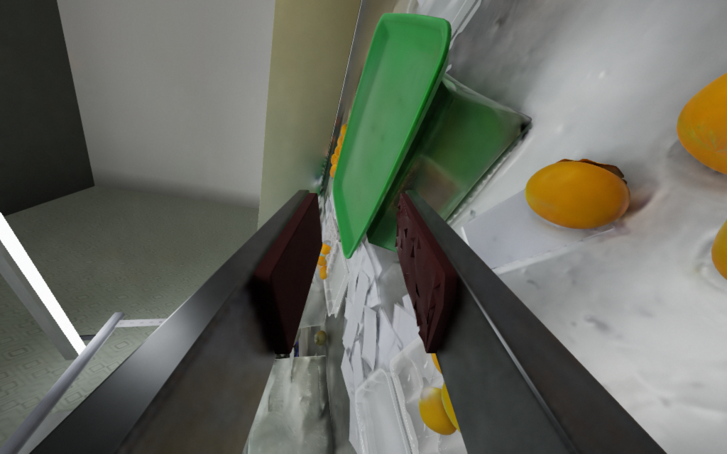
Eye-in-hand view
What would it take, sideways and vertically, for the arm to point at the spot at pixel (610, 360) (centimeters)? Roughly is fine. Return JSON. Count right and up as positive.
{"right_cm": 17, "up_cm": -11}
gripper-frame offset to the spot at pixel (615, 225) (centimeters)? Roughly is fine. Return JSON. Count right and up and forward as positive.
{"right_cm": 18, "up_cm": -3, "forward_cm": 6}
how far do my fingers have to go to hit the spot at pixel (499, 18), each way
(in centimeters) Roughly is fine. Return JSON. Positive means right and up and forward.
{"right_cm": 17, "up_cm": 14, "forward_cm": 28}
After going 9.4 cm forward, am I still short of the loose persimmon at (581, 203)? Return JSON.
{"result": false}
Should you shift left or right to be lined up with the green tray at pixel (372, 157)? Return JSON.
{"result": "right"}
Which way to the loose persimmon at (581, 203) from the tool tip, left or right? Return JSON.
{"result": "right"}
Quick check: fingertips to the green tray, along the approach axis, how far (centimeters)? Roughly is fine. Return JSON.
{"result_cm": 25}
